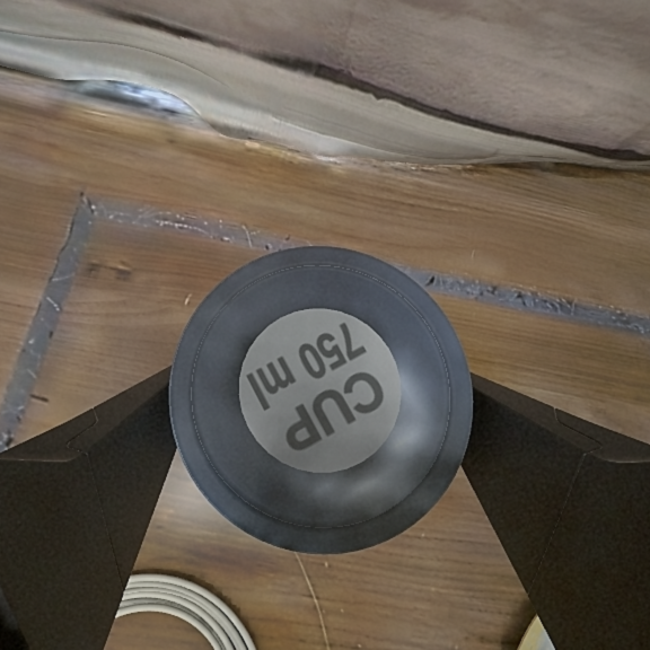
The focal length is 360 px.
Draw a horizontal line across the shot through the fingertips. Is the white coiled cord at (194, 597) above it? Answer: no
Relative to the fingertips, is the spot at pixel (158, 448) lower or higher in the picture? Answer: lower
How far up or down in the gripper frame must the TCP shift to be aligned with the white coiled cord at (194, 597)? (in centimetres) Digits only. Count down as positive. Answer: 20.2
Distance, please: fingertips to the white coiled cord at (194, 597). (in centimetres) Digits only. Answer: 21.8
